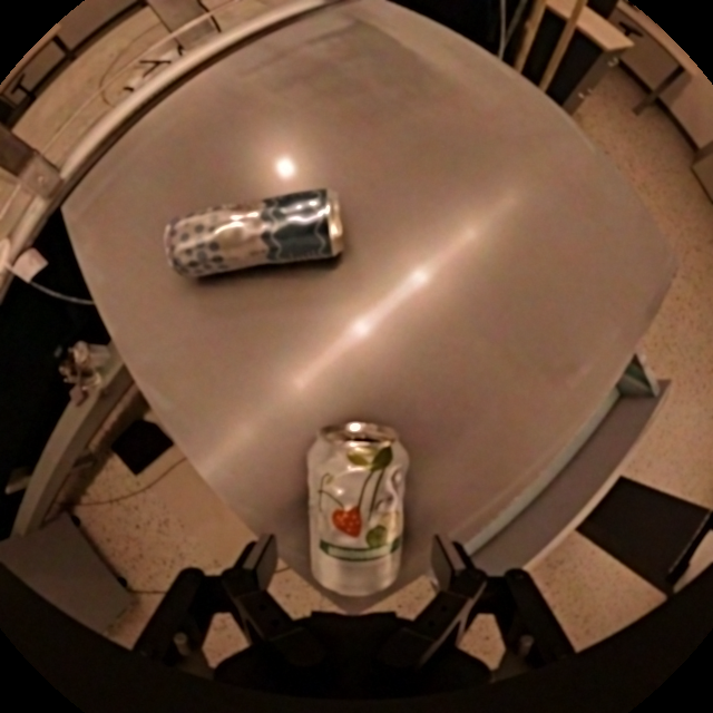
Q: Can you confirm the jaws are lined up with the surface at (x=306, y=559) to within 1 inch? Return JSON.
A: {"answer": false}
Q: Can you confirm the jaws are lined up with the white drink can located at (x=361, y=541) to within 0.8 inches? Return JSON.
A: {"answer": true}
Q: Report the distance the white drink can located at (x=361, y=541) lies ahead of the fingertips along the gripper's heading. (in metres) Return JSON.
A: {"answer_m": 0.019}
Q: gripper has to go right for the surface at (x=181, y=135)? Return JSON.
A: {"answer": false}
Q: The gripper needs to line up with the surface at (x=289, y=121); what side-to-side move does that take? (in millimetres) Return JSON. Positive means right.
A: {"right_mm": -68}
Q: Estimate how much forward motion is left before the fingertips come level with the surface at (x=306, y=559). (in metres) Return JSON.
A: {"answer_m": 0.084}
